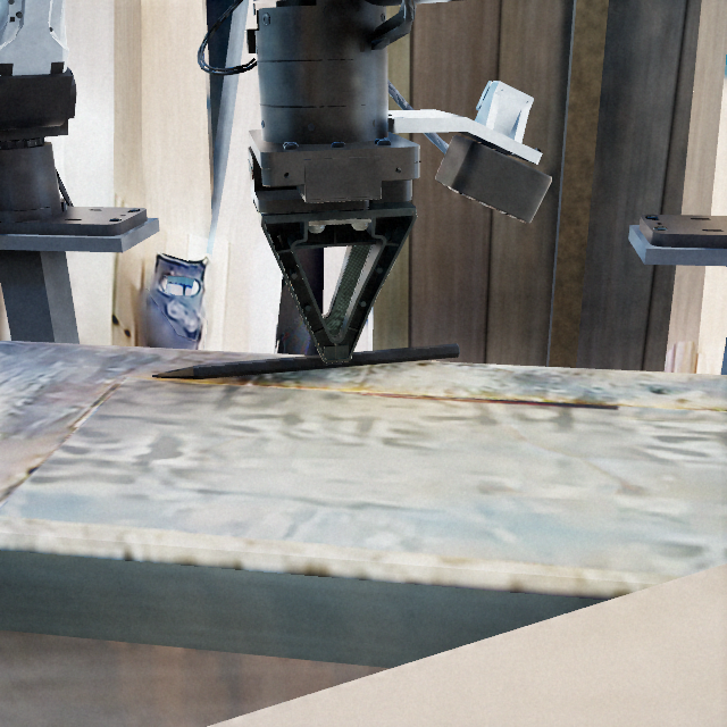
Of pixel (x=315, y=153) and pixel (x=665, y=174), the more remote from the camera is pixel (x=665, y=174).
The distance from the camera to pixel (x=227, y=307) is five feet.
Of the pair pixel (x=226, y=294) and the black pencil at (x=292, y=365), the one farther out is pixel (x=226, y=294).
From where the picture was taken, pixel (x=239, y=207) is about five feet away.
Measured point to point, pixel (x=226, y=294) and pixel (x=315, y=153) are four feet apart.
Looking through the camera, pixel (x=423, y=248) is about seven feet away.
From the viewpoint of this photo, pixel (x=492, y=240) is seven feet away.
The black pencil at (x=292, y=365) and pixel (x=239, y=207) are three feet apart.
